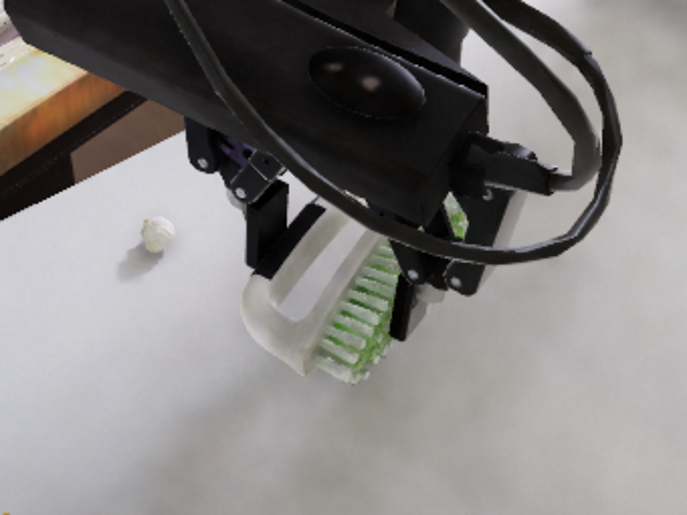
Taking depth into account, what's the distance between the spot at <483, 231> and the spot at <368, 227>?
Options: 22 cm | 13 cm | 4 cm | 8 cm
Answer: 13 cm
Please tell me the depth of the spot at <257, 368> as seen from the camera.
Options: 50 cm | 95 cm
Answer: 50 cm
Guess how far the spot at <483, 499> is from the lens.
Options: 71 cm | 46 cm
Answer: 46 cm
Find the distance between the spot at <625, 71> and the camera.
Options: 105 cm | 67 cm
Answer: 67 cm
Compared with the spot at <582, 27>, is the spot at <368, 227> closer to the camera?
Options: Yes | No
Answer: Yes
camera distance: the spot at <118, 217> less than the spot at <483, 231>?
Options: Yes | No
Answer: No
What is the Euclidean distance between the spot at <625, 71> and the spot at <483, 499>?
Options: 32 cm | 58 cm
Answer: 32 cm
